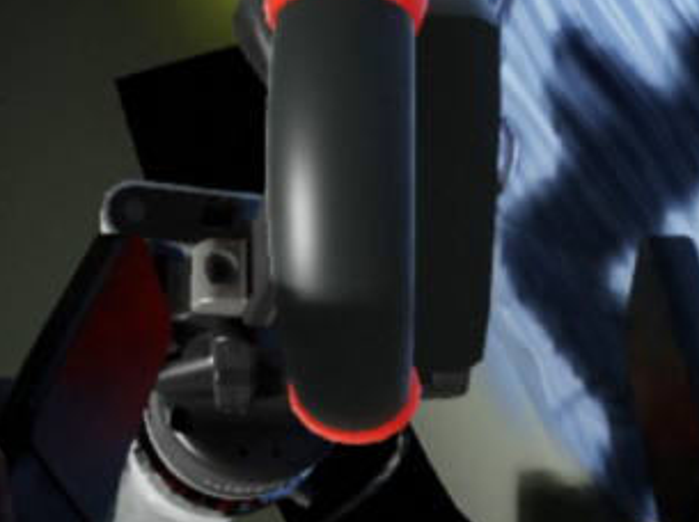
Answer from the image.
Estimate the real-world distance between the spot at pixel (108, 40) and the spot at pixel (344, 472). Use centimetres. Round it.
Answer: 113
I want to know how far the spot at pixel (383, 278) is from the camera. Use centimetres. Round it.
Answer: 9
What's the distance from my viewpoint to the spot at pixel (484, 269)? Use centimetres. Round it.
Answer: 11
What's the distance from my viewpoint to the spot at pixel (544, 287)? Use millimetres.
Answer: 773
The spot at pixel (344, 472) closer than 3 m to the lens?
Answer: Yes
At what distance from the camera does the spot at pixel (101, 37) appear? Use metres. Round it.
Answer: 1.63
